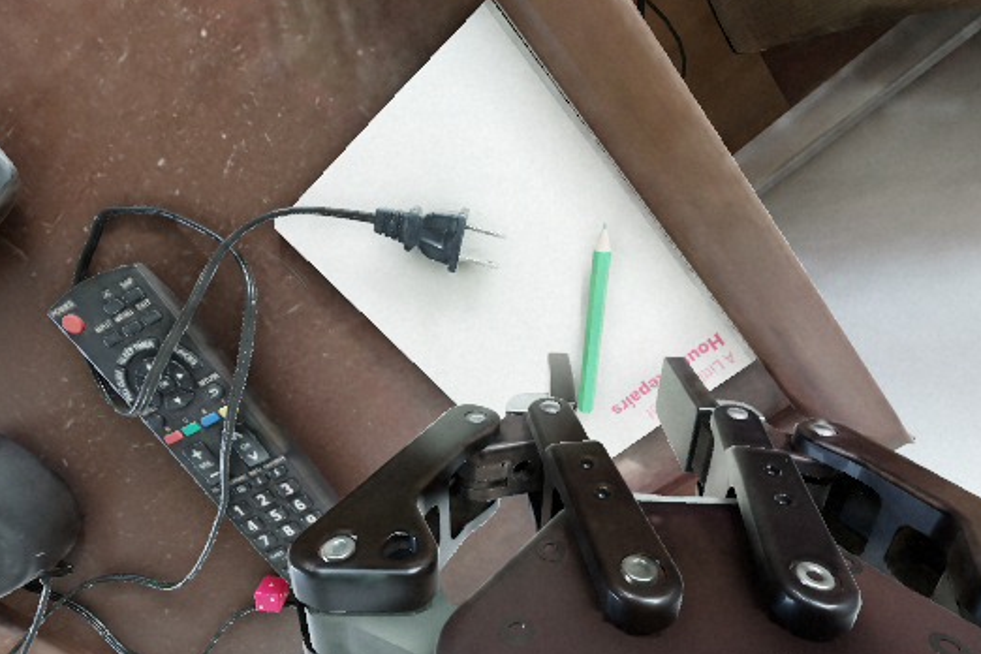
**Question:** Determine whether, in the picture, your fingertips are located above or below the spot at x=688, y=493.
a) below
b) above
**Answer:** b

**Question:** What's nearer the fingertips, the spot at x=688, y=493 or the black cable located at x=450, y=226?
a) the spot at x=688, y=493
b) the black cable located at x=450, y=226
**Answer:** b

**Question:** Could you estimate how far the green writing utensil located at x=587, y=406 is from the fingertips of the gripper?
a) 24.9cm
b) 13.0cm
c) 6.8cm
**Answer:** c

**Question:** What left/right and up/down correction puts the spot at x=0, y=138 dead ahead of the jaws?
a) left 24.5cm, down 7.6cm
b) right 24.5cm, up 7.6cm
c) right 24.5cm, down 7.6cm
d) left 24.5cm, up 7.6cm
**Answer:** d

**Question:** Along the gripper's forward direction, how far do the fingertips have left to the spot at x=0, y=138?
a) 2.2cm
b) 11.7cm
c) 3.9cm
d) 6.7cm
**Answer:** d

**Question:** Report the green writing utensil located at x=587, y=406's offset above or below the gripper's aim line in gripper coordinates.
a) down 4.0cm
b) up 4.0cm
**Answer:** a

